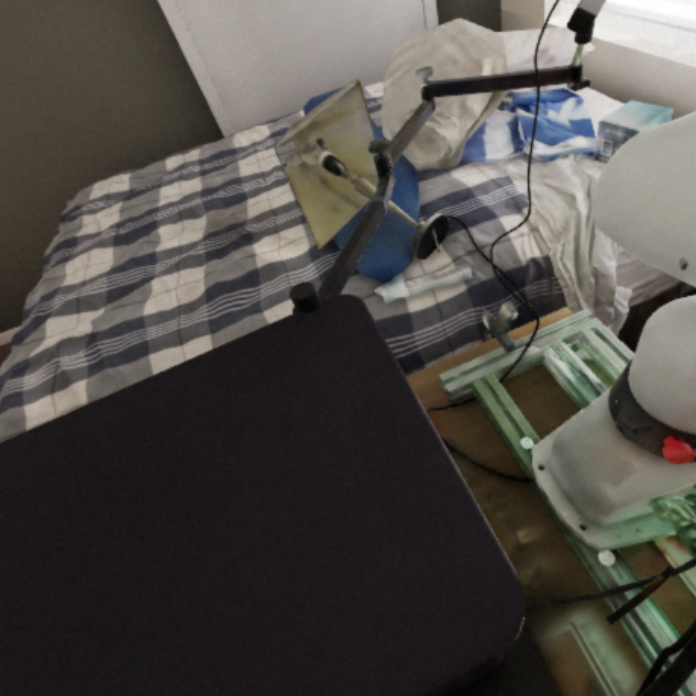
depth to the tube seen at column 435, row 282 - 38.9 inches.
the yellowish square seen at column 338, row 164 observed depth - 40.1 inches.
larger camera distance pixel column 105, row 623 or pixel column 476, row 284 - Pixel column 476, row 284.
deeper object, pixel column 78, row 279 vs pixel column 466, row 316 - Pixel column 78, row 279.
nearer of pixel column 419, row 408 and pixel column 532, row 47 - Pixel column 419, row 408.
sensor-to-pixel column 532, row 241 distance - 39.5 inches.
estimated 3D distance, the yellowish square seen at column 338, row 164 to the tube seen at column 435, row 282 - 14.3 inches.
